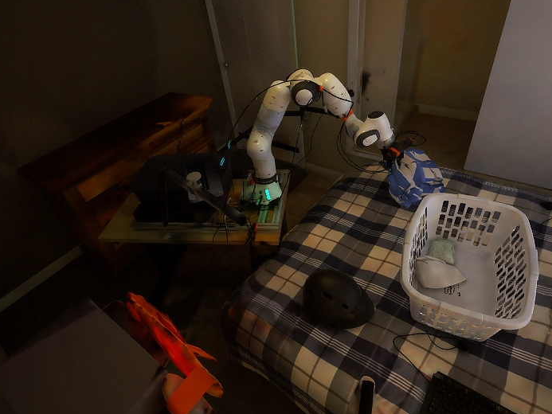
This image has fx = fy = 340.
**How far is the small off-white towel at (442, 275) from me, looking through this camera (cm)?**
144

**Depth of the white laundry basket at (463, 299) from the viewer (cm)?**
140

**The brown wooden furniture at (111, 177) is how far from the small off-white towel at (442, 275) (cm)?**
209

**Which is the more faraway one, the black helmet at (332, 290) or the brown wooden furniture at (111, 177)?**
brown wooden furniture

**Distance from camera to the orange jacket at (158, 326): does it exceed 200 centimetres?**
Nope.

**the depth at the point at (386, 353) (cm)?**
124

